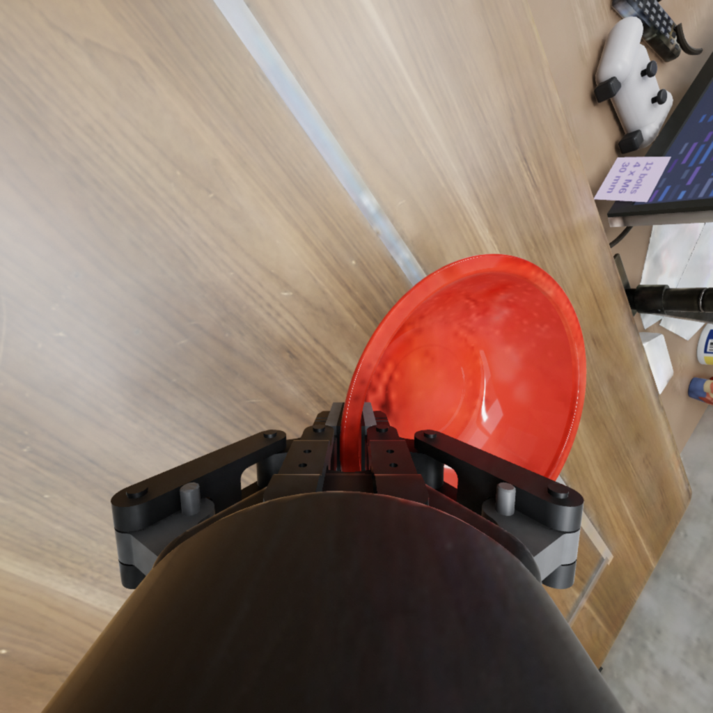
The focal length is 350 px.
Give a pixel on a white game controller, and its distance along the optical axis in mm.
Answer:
(624, 87), 468 mm

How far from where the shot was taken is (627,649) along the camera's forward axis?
0.68 m

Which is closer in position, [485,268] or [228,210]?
[485,268]

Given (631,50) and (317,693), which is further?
(631,50)

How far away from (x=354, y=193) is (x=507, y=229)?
0.19 meters

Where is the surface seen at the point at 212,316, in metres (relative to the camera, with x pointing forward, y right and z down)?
(0.250, -0.104, -0.029)

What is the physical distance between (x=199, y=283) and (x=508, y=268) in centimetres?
19.9

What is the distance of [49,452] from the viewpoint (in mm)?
218

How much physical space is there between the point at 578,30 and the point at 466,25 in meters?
0.27

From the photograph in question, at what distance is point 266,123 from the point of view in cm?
24.6

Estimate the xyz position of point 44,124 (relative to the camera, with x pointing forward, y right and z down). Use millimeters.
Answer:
(194, -175, -130)

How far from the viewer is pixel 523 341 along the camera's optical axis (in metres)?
0.22

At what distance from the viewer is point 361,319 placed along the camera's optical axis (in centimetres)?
30.8

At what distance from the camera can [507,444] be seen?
0.23 metres

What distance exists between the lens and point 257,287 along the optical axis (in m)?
0.26

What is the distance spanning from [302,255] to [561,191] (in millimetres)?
331

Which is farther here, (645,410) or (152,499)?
(645,410)

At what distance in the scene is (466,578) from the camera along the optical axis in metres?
0.04
